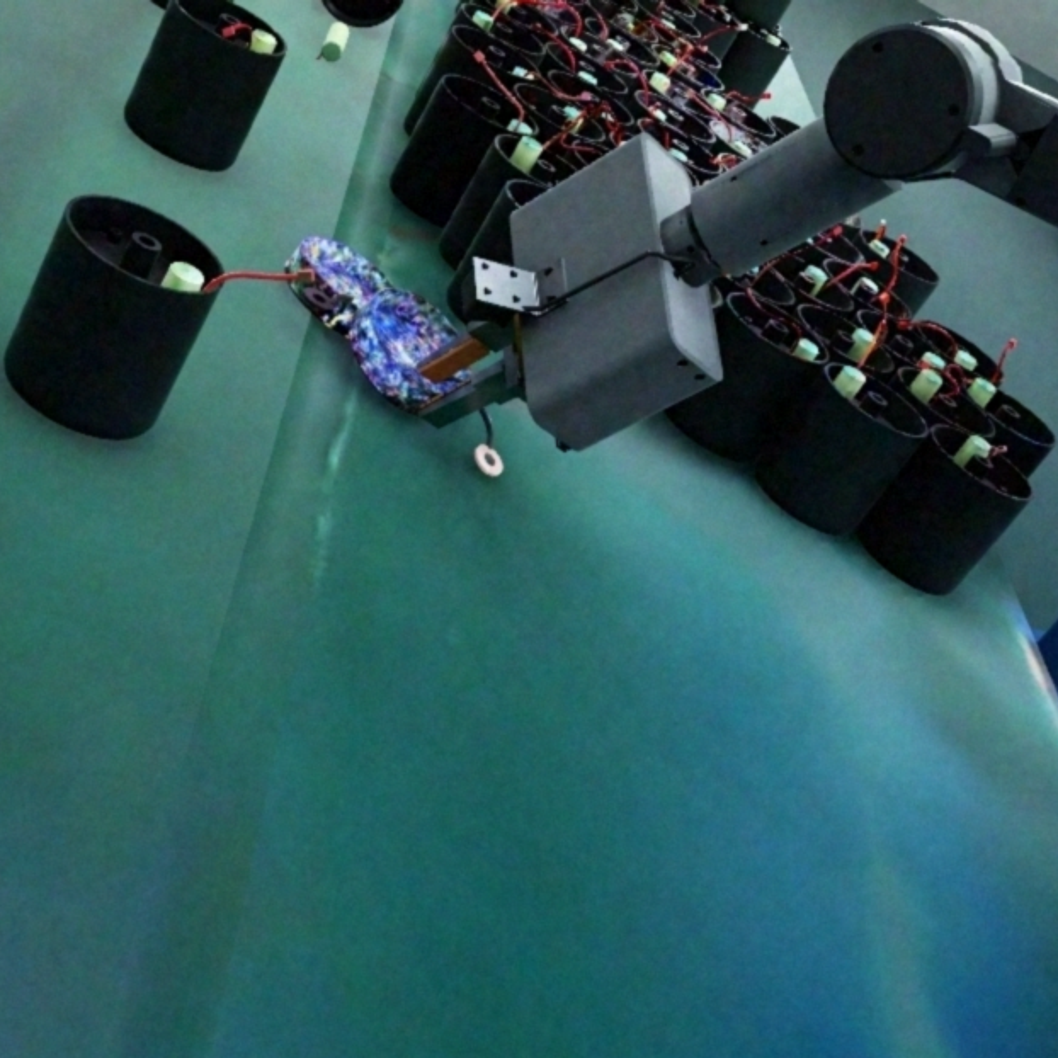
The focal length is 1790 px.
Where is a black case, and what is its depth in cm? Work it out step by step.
Location: (958, 483)
Opposite edges: (896, 576), (994, 445)
Span in the image = sqrt((994 - 896)^2 + (576 - 445)^2) = 164 px
True span ≈ 9.8 cm
Depth = focal length * true span / span in the image = 1790 * 9.8 / 164 = 107.0 cm
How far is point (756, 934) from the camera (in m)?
0.751
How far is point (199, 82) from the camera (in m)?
1.050
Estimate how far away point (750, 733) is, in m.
0.882
